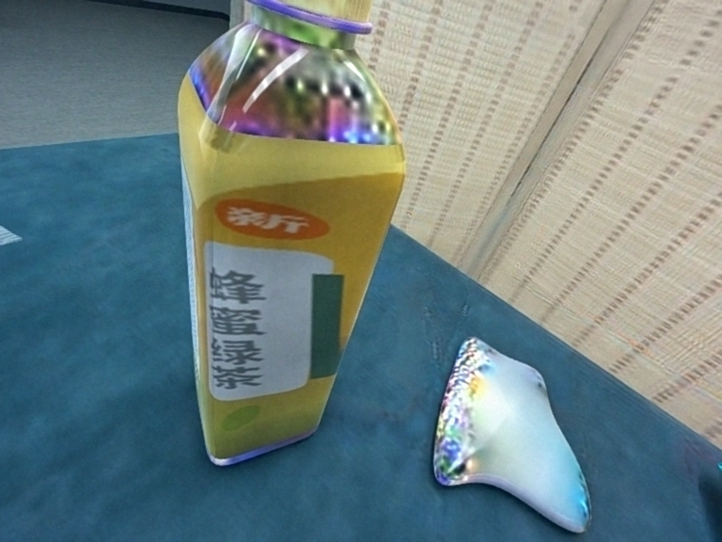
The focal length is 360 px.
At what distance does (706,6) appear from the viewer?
0.42m

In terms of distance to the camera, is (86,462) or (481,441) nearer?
(86,462)

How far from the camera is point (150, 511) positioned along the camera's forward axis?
0.505 ft

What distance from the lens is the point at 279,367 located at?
0.439 ft

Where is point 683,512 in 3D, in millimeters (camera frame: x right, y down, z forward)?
(193, 144, 214)

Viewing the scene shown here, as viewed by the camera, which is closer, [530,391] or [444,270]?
[530,391]

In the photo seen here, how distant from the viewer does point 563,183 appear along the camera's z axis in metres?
0.58

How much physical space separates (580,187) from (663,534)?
0.49 meters

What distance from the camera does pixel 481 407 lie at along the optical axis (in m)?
0.22

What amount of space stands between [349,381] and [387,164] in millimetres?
164

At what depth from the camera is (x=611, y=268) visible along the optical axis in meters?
0.55

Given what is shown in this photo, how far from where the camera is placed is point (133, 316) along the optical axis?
0.22 metres

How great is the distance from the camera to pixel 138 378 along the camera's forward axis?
0.642ft

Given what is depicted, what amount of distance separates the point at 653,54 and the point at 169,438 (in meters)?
0.67

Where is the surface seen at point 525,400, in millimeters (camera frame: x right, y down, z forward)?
(105, 83, 229)

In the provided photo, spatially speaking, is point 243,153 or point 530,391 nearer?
point 243,153

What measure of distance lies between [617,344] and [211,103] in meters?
0.68
